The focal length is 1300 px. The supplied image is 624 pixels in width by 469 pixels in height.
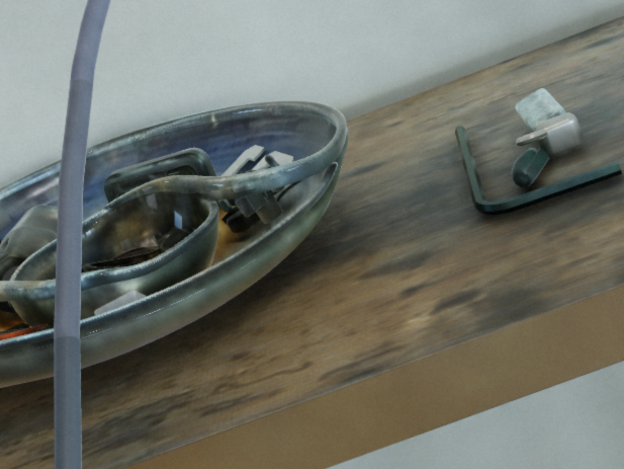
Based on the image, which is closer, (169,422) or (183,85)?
(169,422)

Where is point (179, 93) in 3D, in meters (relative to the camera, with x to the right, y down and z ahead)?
(-0.084, -0.089, 0.820)

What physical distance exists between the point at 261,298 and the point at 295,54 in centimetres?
25.4

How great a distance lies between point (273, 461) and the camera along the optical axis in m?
0.506

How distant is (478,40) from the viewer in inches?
32.51

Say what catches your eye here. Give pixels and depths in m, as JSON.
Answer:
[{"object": "hex key", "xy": [509, 207], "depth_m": 0.592}, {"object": "pale grey-green block", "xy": [540, 104], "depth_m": 0.659}]

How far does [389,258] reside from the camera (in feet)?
1.960

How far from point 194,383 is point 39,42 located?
1.095 feet

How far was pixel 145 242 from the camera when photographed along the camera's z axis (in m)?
0.651

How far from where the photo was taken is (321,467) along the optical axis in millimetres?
509

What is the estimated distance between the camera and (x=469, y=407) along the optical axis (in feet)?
1.658

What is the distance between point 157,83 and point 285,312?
11.03 inches

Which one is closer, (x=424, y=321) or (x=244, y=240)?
(x=424, y=321)

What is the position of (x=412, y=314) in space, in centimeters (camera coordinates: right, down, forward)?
(4.1, 3.3, 53.5)

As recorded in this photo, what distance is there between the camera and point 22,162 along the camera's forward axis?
0.825m

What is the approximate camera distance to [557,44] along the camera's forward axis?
82.4 centimetres

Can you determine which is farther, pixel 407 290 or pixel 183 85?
pixel 183 85

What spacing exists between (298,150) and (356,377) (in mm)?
236
